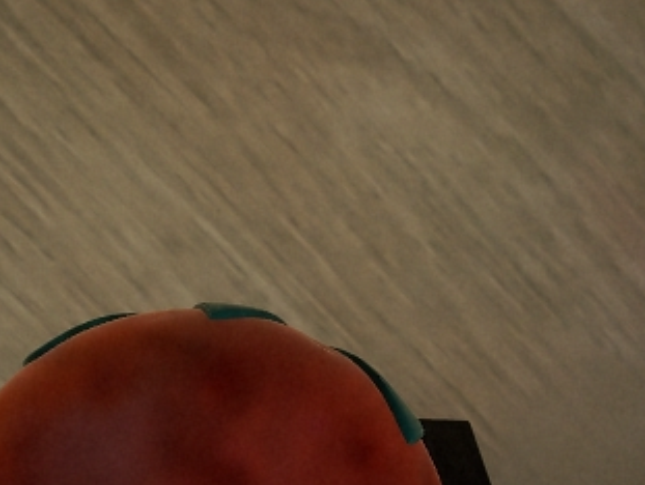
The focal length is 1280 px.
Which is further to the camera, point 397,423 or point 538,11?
point 538,11

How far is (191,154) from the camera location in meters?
0.223

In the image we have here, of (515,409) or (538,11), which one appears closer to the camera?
(538,11)

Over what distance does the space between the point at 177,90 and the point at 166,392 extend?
0.131 meters

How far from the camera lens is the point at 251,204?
0.744 ft

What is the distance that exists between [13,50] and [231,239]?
0.165 feet

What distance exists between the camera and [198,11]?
0.703ft

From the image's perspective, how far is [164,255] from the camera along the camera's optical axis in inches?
9.04

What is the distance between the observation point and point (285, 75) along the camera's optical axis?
21.9 centimetres

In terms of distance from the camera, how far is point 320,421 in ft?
0.316

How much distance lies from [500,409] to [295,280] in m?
0.046

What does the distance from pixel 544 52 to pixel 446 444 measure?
4.61 inches

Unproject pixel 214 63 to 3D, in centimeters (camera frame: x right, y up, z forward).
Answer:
(-1.8, 3.1, 21.8)

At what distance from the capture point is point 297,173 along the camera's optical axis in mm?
225

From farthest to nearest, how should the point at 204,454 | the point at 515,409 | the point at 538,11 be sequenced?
the point at 515,409
the point at 538,11
the point at 204,454

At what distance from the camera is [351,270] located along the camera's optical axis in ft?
0.760

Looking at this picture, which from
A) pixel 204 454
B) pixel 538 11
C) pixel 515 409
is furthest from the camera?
pixel 515 409

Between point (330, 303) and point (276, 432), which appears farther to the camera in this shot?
point (330, 303)

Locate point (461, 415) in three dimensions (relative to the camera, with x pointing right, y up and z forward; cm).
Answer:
(2.6, -3.2, 24.2)

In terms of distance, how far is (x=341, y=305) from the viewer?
234mm

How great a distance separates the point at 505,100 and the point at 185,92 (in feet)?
0.180

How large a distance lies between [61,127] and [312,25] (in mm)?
47

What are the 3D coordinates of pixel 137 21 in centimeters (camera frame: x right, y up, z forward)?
(-3.1, 3.7, 21.5)
